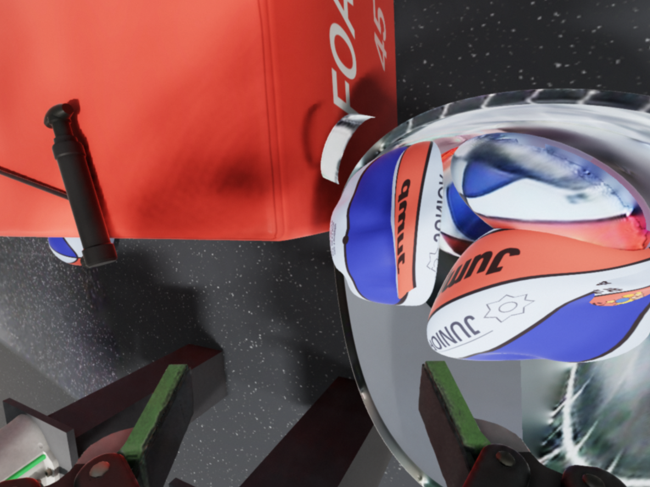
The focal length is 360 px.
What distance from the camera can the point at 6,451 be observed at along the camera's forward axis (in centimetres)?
63.2

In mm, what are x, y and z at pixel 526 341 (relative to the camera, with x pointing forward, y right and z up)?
(346, 188, -92)

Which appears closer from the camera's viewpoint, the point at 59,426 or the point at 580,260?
the point at 580,260

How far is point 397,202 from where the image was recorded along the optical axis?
11.44 inches

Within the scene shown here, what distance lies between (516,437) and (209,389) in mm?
1014

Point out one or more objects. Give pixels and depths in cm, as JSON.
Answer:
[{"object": "black hand pump", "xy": [95, 235], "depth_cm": 45.7}]

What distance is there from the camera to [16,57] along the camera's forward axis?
52.6 cm

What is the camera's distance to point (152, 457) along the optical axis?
4.06 inches

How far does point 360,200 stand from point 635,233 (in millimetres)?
237

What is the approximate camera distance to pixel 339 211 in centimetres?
34.9

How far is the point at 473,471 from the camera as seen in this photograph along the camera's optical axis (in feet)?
0.307

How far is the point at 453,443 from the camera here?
108 mm

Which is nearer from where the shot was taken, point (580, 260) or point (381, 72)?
point (580, 260)

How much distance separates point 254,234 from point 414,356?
29.7 cm

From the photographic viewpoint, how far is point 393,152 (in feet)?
1.089

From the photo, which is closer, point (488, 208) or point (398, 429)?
point (488, 208)

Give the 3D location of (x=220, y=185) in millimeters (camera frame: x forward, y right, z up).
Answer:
(381, -111, 62)

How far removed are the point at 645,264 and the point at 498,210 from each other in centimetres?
12.5
